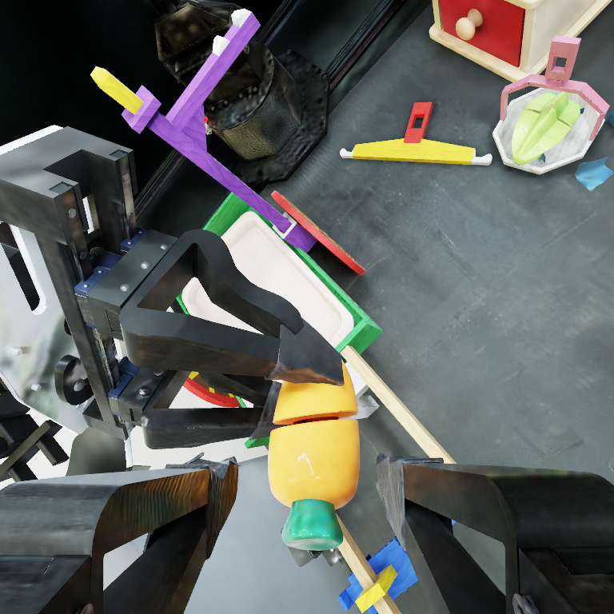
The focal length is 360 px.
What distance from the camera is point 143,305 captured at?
0.12 meters

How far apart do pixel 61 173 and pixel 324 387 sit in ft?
0.36

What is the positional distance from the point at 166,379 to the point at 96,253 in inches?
2.83

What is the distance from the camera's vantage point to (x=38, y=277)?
12.5 centimetres

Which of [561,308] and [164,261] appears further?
[561,308]

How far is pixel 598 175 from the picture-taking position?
1.212ft

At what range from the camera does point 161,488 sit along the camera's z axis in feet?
0.25

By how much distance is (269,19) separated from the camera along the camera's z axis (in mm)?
584

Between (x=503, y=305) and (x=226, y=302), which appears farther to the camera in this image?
(x=503, y=305)

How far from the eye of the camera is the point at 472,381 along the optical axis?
39.2 cm

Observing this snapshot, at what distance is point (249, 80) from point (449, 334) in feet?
1.29

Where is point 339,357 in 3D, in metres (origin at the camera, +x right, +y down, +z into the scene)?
(0.013, 0.020, 0.145)

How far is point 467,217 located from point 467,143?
9.2 cm

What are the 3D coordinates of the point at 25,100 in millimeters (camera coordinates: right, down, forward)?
(-364, -267, 469)

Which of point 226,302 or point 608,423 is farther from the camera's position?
point 608,423

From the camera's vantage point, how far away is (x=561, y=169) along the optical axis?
38.5 cm

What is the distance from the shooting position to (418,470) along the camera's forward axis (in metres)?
0.09
